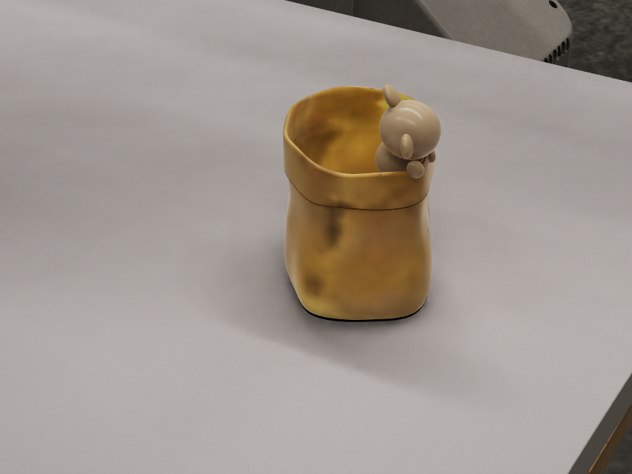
Please determine how far apart pixel (501, 339) and the yellow holder at pixel (353, 261) are. A rough figure will do.
Answer:
7 cm
What depth would a depth sensor at the camera report for pixel (387, 391)? A rough figure will do.
Answer:
It's roughly 55 cm from the lens.
Between pixel (431, 118) and pixel (529, 294), what's the distance? A rough figure will do.
Answer:
I get 11 cm.
distance from camera to pixel (501, 339)? A rough figure will do.
Answer:
I'd say 58 cm.
What's the camera's distance to the yellow holder at pixel (353, 261)? A rough figure will do.
Answer:
58 cm or so.
Guess how far pixel (598, 4) is from the lens. A rough figure will do.
Answer:
About 237 cm from the camera.
